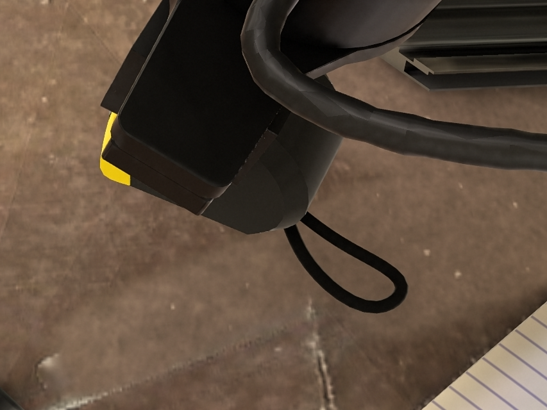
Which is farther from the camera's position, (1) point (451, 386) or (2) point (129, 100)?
(1) point (451, 386)

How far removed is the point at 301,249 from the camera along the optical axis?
0.426 m

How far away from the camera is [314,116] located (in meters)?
0.262

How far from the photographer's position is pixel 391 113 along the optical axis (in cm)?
25.8

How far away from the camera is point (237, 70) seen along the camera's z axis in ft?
1.013

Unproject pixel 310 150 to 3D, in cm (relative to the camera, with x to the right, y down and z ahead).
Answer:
(1.0, -1.4, 40.0)

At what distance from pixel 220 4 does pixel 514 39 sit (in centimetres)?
22.6

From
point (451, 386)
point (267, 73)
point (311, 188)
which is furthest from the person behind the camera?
point (451, 386)

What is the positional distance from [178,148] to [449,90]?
23.8cm

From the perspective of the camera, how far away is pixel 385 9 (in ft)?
0.993

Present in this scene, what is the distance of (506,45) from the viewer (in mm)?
519

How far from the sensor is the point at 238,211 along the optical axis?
16.49 inches

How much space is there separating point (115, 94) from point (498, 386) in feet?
0.574

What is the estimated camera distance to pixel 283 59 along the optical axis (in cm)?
26.6

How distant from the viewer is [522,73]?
0.524 meters

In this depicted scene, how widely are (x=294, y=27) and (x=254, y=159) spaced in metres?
0.039

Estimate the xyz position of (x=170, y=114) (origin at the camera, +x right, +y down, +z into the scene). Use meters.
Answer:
(-0.020, -0.018, 0.300)

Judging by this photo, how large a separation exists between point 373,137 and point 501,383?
0.216 metres

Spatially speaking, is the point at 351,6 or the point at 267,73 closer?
the point at 267,73

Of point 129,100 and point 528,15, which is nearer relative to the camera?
point 129,100

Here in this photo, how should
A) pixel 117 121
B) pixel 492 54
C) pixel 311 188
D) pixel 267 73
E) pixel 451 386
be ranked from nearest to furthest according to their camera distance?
pixel 267 73 < pixel 117 121 < pixel 311 188 < pixel 451 386 < pixel 492 54

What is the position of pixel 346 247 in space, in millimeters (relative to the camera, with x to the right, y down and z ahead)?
(21, 12, 428)
